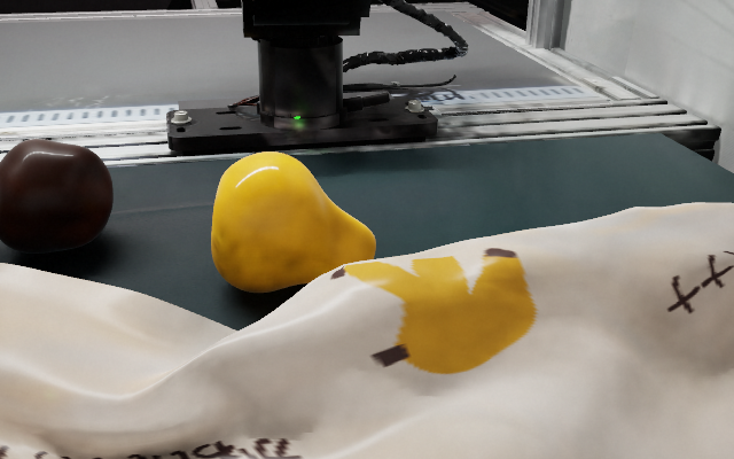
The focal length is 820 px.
What's the distance from my viewpoint to the yellow fruit @ column 265, row 236?
=> 14.4 inches.
Taking depth into account, what's the distance between point column 242, row 432 and the yellow fruit @ column 265, row 236?
=> 7.1 inches.
I need to know which is nearer the camera, the dark fruit @ column 37, row 195 or point column 439, row 422.
=> Point column 439, row 422.
does point column 516, row 156 exceed 10 inches in distance from the camera
Reply YES or NO.
=> YES.
